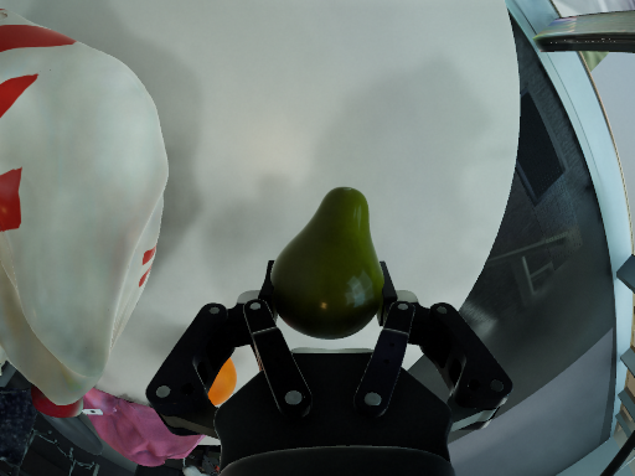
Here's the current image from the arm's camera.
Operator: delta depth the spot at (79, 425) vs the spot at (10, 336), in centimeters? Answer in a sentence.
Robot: Along the depth axis, the spot at (79, 425) lies beyond the spot at (10, 336) by 62.6 centimetres.
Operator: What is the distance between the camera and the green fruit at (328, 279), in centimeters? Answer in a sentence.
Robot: Looking through the camera, the green fruit at (328, 279) is about 13.8 centimetres away.
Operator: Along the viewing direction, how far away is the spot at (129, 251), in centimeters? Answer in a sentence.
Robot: The distance between the lens and the spot at (129, 251) is 15.5 centimetres.
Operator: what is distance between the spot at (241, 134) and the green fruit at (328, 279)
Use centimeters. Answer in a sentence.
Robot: The direct distance between the spot at (241, 134) and the green fruit at (328, 279) works out to 13.8 centimetres.
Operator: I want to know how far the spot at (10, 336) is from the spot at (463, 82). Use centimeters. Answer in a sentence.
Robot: distance from the spot at (10, 336) to the spot at (463, 82) is roughly 40.1 centimetres
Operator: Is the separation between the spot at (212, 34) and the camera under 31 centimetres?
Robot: yes
